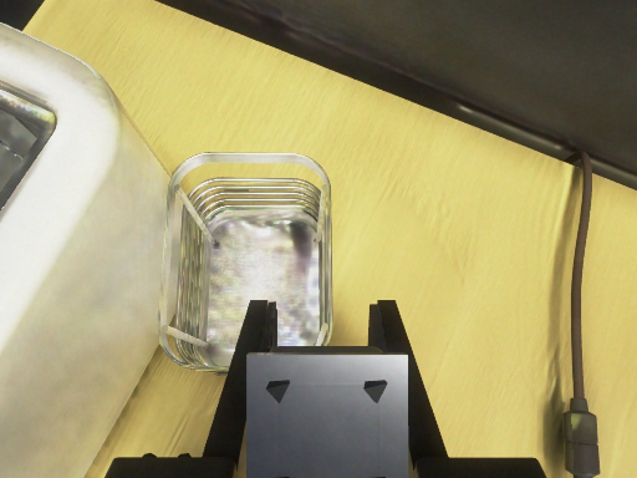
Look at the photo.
To line the gripper up with the dark power cord near <577, 417>, it should move 14.2 cm right and 9.5 cm down.
Relative to where the gripper currently aims, the spot at pixel <296, 188> lies 1.4 cm left and 2.1 cm up.
Relative to my fingers, the wire basket near <205, 308> is on my left.
The lateral shift required before the jaws line up with the spot at pixel <20, 45> is 11.3 cm left.
From the fingertips, the distance to the spot at pixel <115, 382> comes to 14.1 cm.
Ignoring sideways offset, the wire basket near <205, 308> is ahead of the fingertips along the gripper's axis by 11.6 cm.
The dark power cord near <577, 417> lies at roughly 28.8 cm from the camera.
